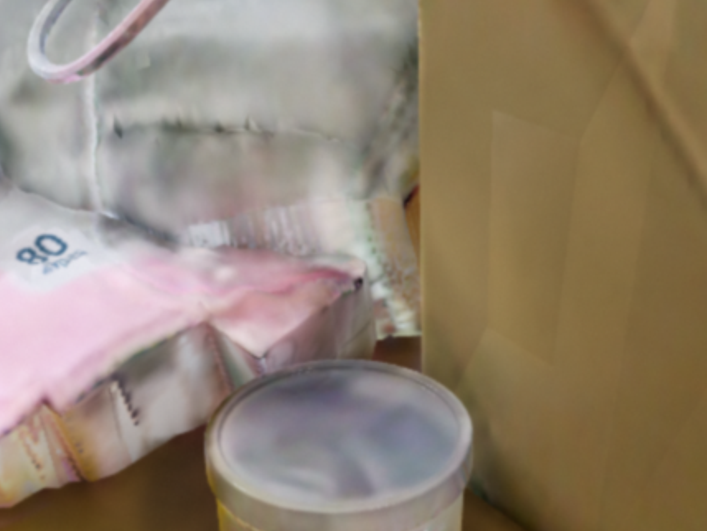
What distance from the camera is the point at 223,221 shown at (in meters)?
0.394

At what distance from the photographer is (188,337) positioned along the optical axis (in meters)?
0.383

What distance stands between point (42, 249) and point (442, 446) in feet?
0.369

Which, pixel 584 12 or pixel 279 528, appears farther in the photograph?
pixel 279 528

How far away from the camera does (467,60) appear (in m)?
0.347

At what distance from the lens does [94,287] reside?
381 millimetres

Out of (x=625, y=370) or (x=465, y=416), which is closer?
(x=625, y=370)

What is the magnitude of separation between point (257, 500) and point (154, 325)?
2.21 inches

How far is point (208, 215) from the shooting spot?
39.2cm

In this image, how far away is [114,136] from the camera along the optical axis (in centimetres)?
39.1

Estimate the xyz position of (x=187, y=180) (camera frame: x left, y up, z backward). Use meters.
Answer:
(0.041, 0.021, -0.386)

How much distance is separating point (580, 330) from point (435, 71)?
0.067 m

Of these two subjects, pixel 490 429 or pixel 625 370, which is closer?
pixel 625 370

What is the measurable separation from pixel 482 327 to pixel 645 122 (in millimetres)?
81

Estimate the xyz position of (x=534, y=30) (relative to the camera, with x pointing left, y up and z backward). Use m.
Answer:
(-0.038, 0.050, -0.329)

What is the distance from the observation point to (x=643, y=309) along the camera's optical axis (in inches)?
13.00

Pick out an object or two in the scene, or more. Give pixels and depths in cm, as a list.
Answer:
- pink wipes pack (132, 340): 37.2 cm

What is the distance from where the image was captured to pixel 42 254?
1.288 ft
